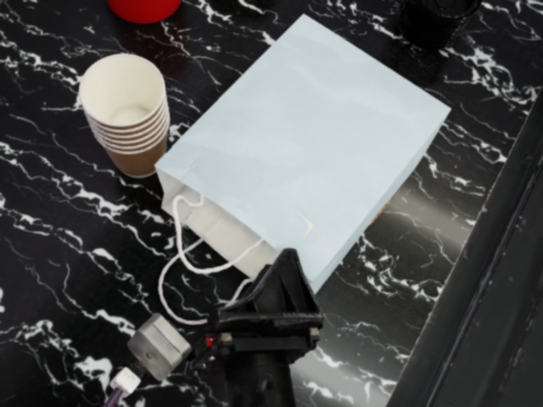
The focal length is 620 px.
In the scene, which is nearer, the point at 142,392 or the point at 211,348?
the point at 211,348

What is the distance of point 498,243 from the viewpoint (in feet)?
2.582

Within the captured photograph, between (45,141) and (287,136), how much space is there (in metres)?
0.326

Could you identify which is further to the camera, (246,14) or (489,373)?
(246,14)

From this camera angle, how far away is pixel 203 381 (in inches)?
26.93

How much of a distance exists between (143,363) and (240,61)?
0.484 m

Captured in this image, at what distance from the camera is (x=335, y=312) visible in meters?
0.725

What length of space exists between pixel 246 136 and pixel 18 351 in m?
0.343

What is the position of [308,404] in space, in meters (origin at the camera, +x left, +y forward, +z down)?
(-0.040, 0.682, 0.221)

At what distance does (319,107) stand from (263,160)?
94 millimetres

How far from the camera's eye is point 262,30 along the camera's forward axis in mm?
874

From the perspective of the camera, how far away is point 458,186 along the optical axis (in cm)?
80.1

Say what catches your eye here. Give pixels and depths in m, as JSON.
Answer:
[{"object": "light blue paper bag", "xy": [314, 96], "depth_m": 0.685}, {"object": "paper cup", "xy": [126, 87], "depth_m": 0.703}]

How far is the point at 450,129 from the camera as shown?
2.736 feet

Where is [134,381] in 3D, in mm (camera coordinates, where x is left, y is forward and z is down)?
(111, 506, 145)

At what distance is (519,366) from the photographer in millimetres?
713

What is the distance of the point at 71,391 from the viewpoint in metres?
0.670

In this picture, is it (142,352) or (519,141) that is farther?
(519,141)
